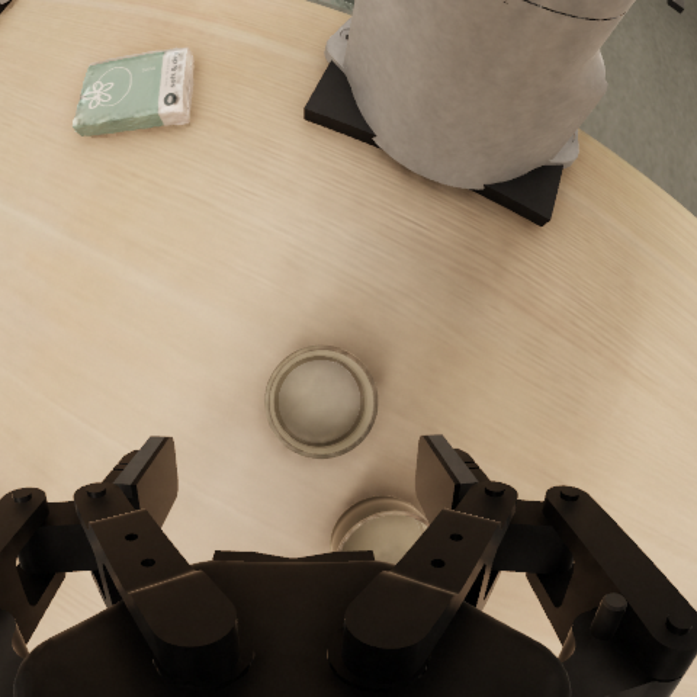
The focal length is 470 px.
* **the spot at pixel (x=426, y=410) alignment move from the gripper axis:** 7.5 centimetres to the right / 2.0 centimetres down
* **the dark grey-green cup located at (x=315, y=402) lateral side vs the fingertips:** right
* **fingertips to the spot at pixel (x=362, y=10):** 3.6 centimetres to the right / 20.8 centimetres up / 10.2 centimetres forward
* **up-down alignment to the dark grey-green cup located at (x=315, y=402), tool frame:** 1.5 centimetres down
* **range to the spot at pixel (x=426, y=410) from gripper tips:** 13.4 centimetres
